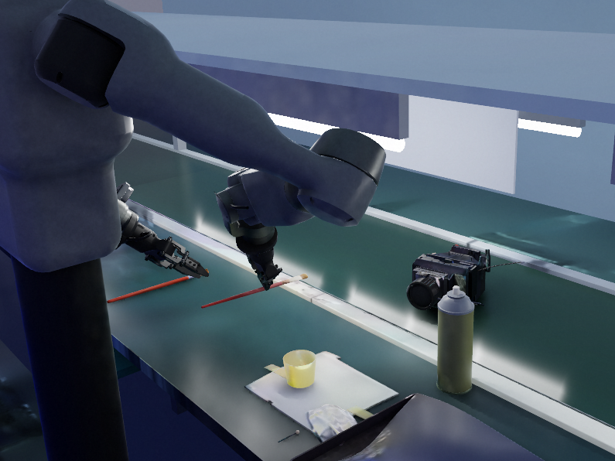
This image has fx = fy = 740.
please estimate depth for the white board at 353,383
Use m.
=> About 1.4 metres.
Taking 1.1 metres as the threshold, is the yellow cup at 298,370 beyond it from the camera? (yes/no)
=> Yes.
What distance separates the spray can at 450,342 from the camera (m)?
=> About 1.3 metres.
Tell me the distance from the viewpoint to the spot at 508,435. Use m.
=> About 1.2 metres.
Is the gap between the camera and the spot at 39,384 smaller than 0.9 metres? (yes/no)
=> No.
